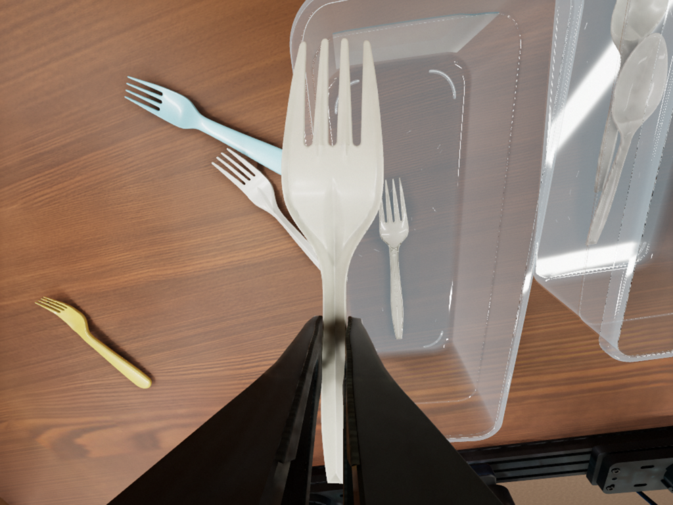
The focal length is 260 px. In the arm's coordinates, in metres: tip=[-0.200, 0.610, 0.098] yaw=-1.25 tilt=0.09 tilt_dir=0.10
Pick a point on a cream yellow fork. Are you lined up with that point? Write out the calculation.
Cream yellow fork: at (138, 377)
Going straight down, the gripper lands at: (340, 215)
Gap right in the image ≈ -0.251 m
Gap up in the image ≈ -0.216 m
Image right, in the arm's axes = (cos(yaw), sin(yaw)) = (cos(-1.25), sin(-1.25)) = (0.315, -0.949)
Image up, in the arm's axes = (-sin(yaw), cos(yaw)) = (0.949, 0.315)
Move = gap right * image right + gap up * image up = -0.251 * (0.315, -0.949) + (-0.216) * (0.949, 0.315) = (-0.284, 0.170) m
Target = tip + move = (-0.200, 0.610) + (-0.284, 0.170) = (-0.484, 0.780) m
Distance to move = sqrt((-0.284)^2 + 0.170^2) = 0.331 m
Lined up (within 0.02 m)? 0.331 >= 0.02, so no
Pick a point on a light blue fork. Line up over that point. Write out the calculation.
Light blue fork: at (180, 110)
Going straight down, the gripper lands at: (340, 215)
Gap right in the image ≈ -0.137 m
Gap up in the image ≈ 0.087 m
Image right, in the arm's axes = (cos(yaw), sin(yaw)) = (cos(-1.25), sin(-1.25)) = (0.315, -0.949)
Image up, in the arm's axes = (-sin(yaw), cos(yaw)) = (0.949, 0.315)
Move = gap right * image right + gap up * image up = -0.137 * (0.315, -0.949) + 0.087 * (0.949, 0.315) = (0.039, 0.157) m
Target = tip + move = (-0.200, 0.610) + (0.039, 0.157) = (-0.161, 0.767) m
Distance to move = sqrt(0.039^2 + 0.157^2) = 0.162 m
Lined up already (within 0.02 m)? 0.162 >= 0.02, so no
